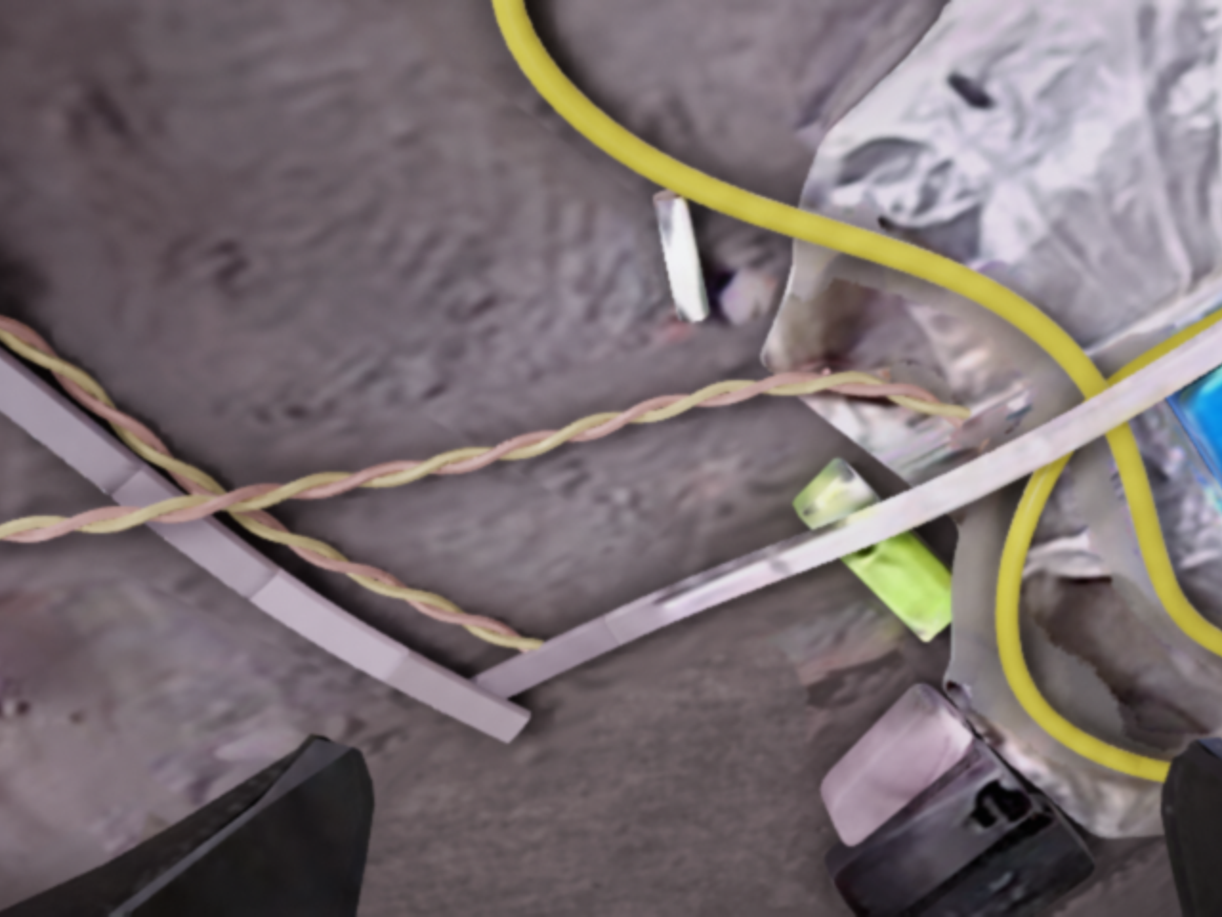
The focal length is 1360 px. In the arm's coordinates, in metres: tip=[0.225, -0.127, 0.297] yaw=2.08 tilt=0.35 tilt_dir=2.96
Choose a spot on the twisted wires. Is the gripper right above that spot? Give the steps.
Twisted wires: at (934, 405)
Where the gripper would land: (526, 138)
Gap right in the image ≈ 0.108 m
Gap up in the image ≈ -0.081 m
Image right, in the arm's axes = (cos(yaw), sin(yaw)) = (cos(2.08), sin(2.08)) = (-0.487, 0.873)
Image up, in the arm's axes = (-sin(yaw), cos(yaw)) = (-0.873, -0.487)
Move = gap right × image right + gap up × image up = 0.108 × (-0.487, 0.873) + (-0.081) × (-0.873, -0.487) = (0.018, 0.134) m
New position = tip + move = (0.225, -0.127) + (0.018, 0.134) = (0.243, 0.007) m
Length of the move = √(0.018² + 0.134²) = 0.135 m
Lined up (within 0.02 m)? 0.135 ≥ 0.02, so no
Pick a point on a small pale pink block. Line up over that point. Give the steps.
Small pale pink block: at (900, 767)
Where the gripper would land: (526, 138)
Gap right in the image ≈ 0.105 m
Gap up in the image ≈ -0.216 m
Image right, in the arm's axes = (cos(yaw), sin(yaw)) = (cos(2.08), sin(2.08)) = (-0.487, 0.873)
Image up, in the arm's axes = (-sin(yaw), cos(yaw)) = (-0.873, -0.487)
Move = gap right × image right + gap up × image up = 0.105 × (-0.487, 0.873) + (-0.216) × (-0.873, -0.487) = (0.137, 0.197) m
New position = tip + move = (0.225, -0.127) + (0.137, 0.197) = (0.362, 0.070) m
Length of the move = √(0.137² + 0.197²) = 0.240 m
Lined up to begin with (within 0.02 m)? 0.240 ≥ 0.02, so no
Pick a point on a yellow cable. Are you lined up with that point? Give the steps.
Yellow cable: at (1014, 556)
Where the gripper would land: (526, 138)
Gap right in the image ≈ 0.133 m
Gap up in the image ≈ -0.129 m
Image right, in the arm's axes = (cos(yaw), sin(yaw)) = (cos(2.08), sin(2.08)) = (-0.487, 0.873)
Image up, in the arm's axes = (-sin(yaw), cos(yaw)) = (-0.873, -0.487)
Move = gap right × image right + gap up × image up = 0.133 × (-0.487, 0.873) + (-0.129) × (-0.873, -0.487) = (0.048, 0.179) m
New position = tip + move = (0.225, -0.127) + (0.048, 0.179) = (0.273, 0.052) m
Length of the move = √(0.048² + 0.179²) = 0.185 m
Lined up (within 0.02 m)? 0.185 ≥ 0.02, so no
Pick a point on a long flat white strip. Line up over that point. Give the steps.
Long flat white strip: at (1137, 392)
Where the gripper would land: (526, 138)
Gap right in the image ≈ 0.163 m
Gap up in the image ≈ -0.077 m
Image right, in the arm's axes = (cos(yaw), sin(yaw)) = (cos(2.08), sin(2.08)) = (-0.487, 0.873)
Image up, in the arm's axes = (-sin(yaw), cos(yaw)) = (-0.873, -0.487)
Move = gap right × image right + gap up × image up = 0.163 × (-0.487, 0.873) + (-0.077) × (-0.873, -0.487) = (-0.012, 0.180) m
New position = tip + move = (0.225, -0.127) + (-0.012, 0.180) = (0.213, 0.053) m
Length of the move = √((-0.012)² + 0.180²) = 0.180 m
Lined up to begin with (within 0.02 m)? 0.180 ≥ 0.02, so no
